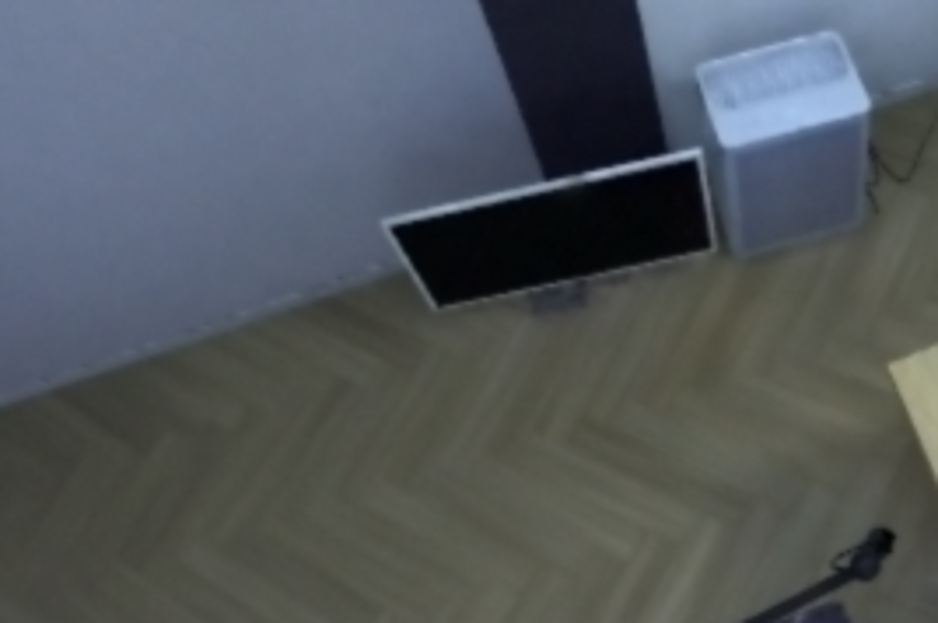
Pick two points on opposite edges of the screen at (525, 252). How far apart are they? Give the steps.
Actual span: about 71.5 cm
Opposite edges: (413, 278), (710, 211)
Apparent span = sqrt((710 - 413)^2 + (278 - 211)^2) = 304 px
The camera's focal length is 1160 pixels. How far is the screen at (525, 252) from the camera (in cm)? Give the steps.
Distance = focal length * actual span / apparent span = 1160 * 71.5 / 304 = 272.8 cm
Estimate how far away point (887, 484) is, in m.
2.488
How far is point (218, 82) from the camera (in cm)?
238.6
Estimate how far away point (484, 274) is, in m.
2.750
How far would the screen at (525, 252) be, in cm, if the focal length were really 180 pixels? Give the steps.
Distance = focal length * actual span / apparent span = 180 * 71.5 / 304 = 42.3 cm
